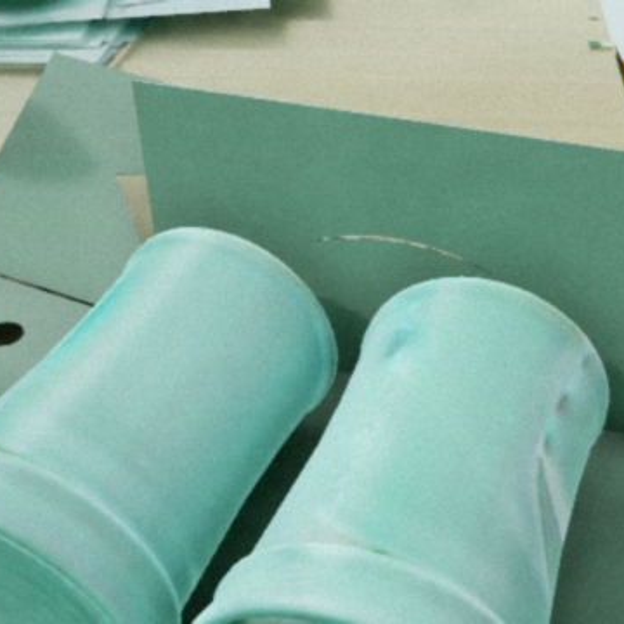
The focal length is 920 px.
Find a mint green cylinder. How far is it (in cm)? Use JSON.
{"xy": [111, 413], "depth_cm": 14.6}
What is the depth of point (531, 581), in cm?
13.2
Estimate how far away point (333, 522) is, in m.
0.13
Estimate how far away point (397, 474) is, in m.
0.13
